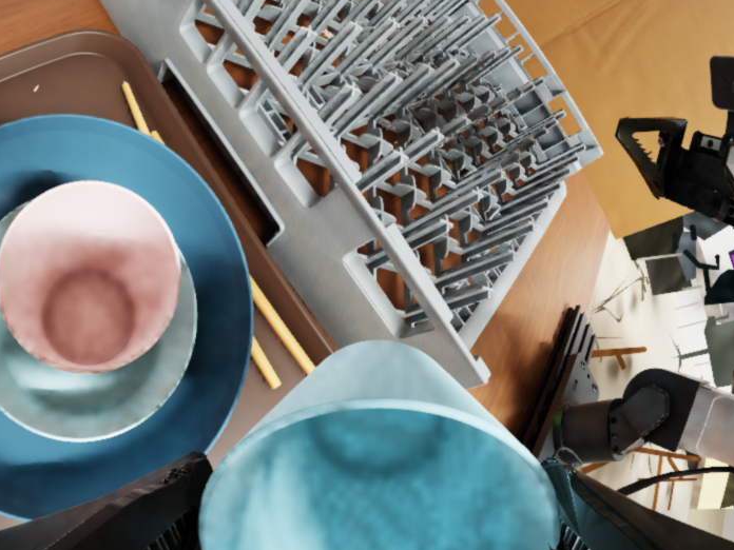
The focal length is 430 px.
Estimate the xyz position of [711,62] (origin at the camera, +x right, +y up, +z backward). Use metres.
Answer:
(0.255, 0.167, -0.220)

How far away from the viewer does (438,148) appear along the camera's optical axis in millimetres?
426

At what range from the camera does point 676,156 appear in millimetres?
276

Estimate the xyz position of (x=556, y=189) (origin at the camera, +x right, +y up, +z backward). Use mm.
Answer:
(198, 93, -415)

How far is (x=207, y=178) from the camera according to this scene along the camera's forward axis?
265 millimetres

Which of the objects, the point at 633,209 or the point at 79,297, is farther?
the point at 633,209

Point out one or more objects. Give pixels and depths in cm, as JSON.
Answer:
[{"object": "wooden chopstick", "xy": [294, 353], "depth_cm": 27.3}, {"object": "blue cup", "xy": [359, 466], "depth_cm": 15.4}, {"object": "pink cup", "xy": [91, 263], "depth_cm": 20.0}]

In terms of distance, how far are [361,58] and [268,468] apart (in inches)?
13.97

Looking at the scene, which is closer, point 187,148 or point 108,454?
point 108,454

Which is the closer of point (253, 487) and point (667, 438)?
point (253, 487)

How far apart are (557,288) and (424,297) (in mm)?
380

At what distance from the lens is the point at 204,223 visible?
0.759 ft

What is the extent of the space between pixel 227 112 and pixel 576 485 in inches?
10.20

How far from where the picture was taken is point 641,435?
288 millimetres

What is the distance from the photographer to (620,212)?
74.2 centimetres

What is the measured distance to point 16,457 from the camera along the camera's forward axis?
0.151 m

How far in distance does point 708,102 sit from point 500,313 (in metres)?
0.569

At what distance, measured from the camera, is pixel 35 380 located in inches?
6.78
